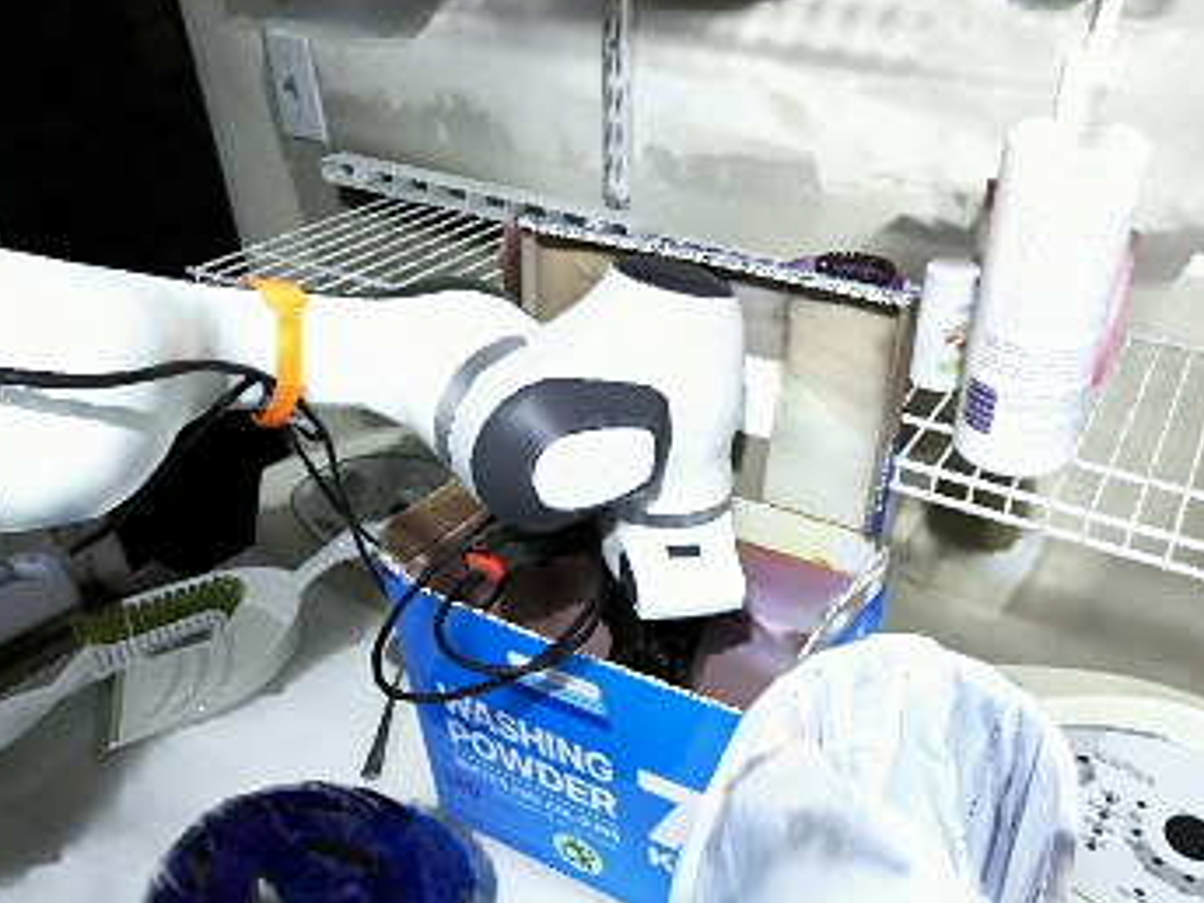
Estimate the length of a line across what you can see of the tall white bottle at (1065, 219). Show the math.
Actual span ≈ 7.9 cm
Endpoints: (994, 202), (1130, 236)
Span in pixels = √((1130 - 994)² + (236 - 202)²) = 140 px
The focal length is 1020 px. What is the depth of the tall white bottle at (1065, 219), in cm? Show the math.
Depth = focal length · actual span / span in pixels = 1020 · 7.9 / 140 = 57.6 cm
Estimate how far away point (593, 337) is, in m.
0.518
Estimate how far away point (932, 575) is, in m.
1.114
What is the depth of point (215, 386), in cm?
49.7
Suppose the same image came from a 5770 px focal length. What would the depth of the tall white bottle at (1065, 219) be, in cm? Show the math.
Depth = focal length · actual span / span in pixels = 5770 · 7.9 / 140 = 325.6 cm
